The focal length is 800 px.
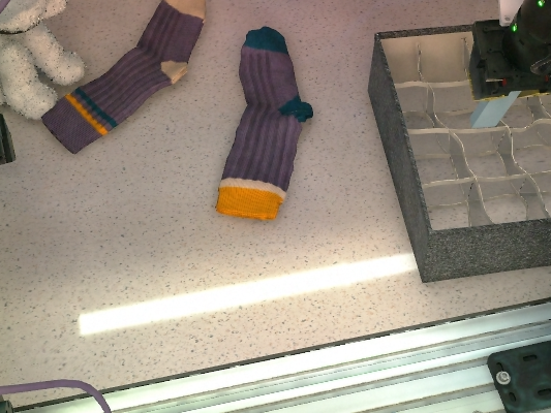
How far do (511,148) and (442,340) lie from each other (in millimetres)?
240

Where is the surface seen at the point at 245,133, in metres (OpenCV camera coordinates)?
(-0.039, -0.095, 1.041)

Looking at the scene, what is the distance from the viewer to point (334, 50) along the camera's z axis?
3.799 ft

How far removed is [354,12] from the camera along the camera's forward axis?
1.207 metres

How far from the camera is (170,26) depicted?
116.8 centimetres

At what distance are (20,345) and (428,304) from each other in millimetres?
456

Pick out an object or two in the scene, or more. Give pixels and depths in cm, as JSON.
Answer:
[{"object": "purple sock", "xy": [273, 102], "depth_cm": 108.0}]

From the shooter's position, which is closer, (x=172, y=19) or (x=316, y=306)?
(x=316, y=306)

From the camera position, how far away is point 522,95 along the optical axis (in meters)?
0.823

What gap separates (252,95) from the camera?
1088mm

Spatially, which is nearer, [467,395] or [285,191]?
[467,395]

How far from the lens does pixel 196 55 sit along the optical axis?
1.155m

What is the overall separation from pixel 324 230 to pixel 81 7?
0.548 metres

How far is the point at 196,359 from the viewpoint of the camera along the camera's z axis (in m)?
0.867

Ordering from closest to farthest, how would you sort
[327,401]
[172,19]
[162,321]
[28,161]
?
1. [327,401]
2. [162,321]
3. [28,161]
4. [172,19]

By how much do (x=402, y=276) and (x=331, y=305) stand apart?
9.3 centimetres

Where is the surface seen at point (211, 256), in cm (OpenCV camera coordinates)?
(-7.6, 5.9, 94.7)

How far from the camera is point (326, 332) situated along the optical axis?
2.901 feet
